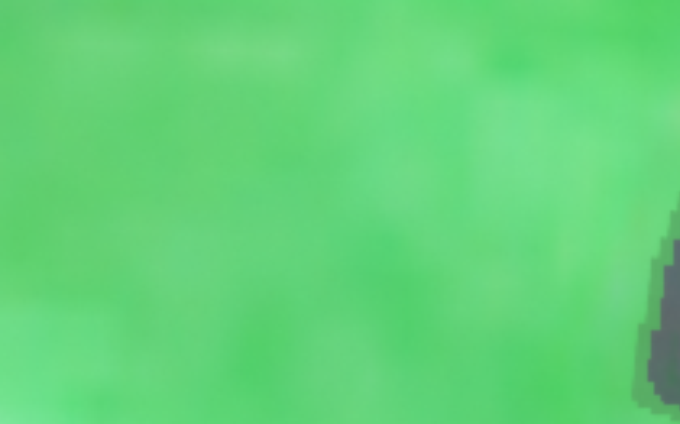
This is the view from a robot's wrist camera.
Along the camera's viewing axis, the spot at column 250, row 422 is 51 millimetres out.
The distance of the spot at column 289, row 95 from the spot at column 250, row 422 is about 10 millimetres.
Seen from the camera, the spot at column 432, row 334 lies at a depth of 50 millimetres.
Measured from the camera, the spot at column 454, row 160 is 49 millimetres away.
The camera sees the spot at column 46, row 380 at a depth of 50 millimetres.
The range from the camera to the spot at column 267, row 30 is 48 millimetres.
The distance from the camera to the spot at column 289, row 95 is 48 millimetres.
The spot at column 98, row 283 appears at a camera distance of 50 millimetres.
